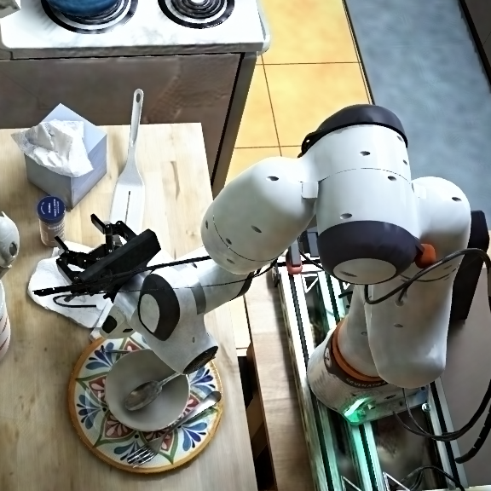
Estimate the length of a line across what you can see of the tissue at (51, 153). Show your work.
Physical span ≈ 9.4 cm
Endpoints: (45, 121), (56, 172)
Apparent span = √((56 − 45)² + (172 − 121)²) = 52 px
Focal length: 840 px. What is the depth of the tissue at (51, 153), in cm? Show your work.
Depth = focal length × physical span / apparent span = 840 × 9.4 / 52 = 151.8 cm
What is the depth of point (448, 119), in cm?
299.9
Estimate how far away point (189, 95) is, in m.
2.007
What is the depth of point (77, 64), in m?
1.860
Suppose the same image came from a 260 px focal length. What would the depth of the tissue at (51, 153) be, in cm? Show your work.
Depth = focal length × physical span / apparent span = 260 × 9.4 / 52 = 47.0 cm
